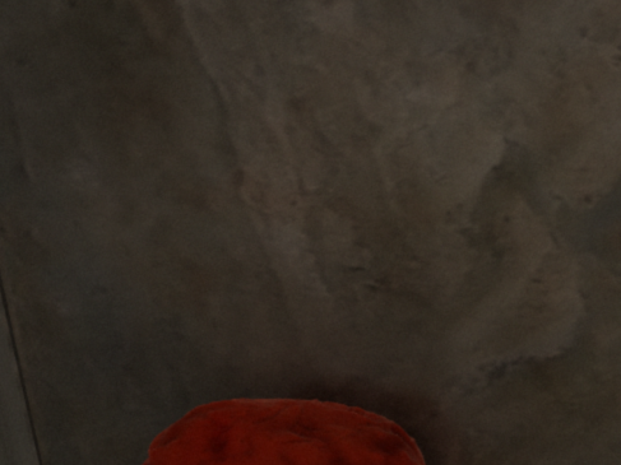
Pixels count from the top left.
Is it pixel (93, 42) or pixel (401, 150) that's closer to the camera? Reply in plain English.

It looks like pixel (401, 150) is nearer.

Tell me the distance between pixel (82, 460) and pixel (616, 436). Answer in cm. Reply in plain English.

Estimated: 14.6 centimetres.

Tell me how far into the scene pixel (548, 31) sits, measured from the camera. Answer in cm. Reply in plain English.

Approximately 15.8 centimetres.

Along the viewing direction, how far away is pixel (120, 143)? Answer in cm. Reply in plain English.

Depth: 19.8 centimetres.

depth from camera for pixel (616, 436)
Answer in cm. Reply in plain English.

Depth: 13.8 centimetres.

What's the depth to pixel (527, 19)? Answer in cm. Reply in plain English.

16.1 centimetres.

